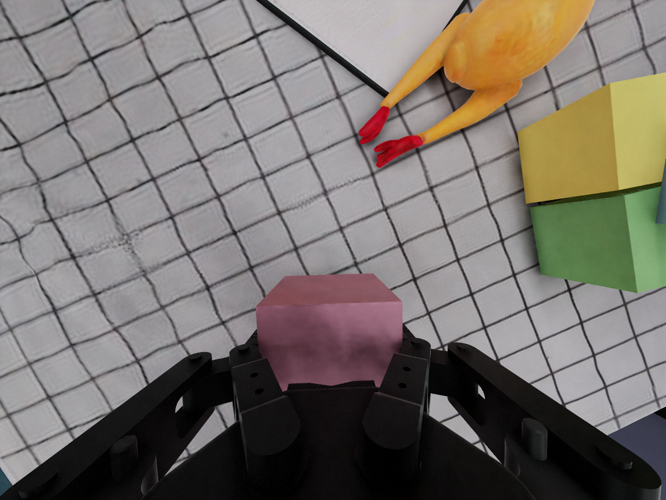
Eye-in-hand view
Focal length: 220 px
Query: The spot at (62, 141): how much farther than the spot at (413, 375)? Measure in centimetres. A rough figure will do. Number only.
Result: 13
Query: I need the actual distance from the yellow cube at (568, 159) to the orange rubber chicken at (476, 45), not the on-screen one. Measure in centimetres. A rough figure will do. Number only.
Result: 12
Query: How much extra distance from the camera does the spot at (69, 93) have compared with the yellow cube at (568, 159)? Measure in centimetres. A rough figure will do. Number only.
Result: 3
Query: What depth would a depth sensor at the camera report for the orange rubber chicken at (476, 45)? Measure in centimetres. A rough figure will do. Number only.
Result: 16
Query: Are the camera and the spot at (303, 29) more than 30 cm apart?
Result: No.
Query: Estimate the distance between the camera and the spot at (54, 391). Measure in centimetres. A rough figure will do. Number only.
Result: 22
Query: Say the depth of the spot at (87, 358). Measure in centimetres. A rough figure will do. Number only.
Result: 22
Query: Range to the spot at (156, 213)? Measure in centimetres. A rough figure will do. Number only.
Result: 21
